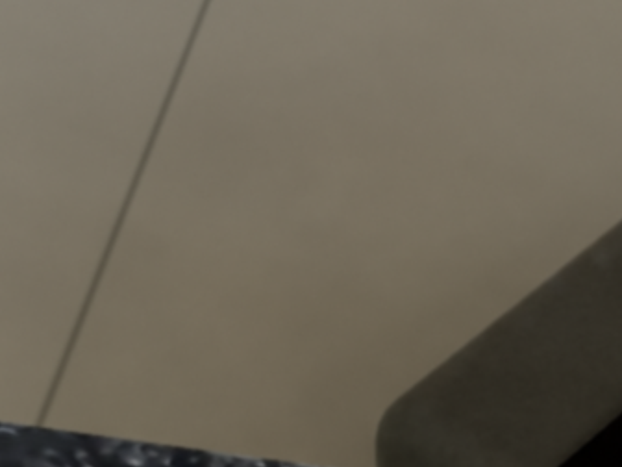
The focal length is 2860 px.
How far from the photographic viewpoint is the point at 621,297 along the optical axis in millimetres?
1918

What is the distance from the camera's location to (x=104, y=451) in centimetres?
145.7

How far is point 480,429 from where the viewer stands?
1826 millimetres

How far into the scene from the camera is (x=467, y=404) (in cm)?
184.3

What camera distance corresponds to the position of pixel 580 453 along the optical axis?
1.799 metres

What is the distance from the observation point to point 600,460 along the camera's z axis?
5.884 feet

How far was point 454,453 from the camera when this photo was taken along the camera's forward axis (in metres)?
1.820

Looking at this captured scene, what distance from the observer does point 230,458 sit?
1452 mm

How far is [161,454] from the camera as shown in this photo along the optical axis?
1454mm
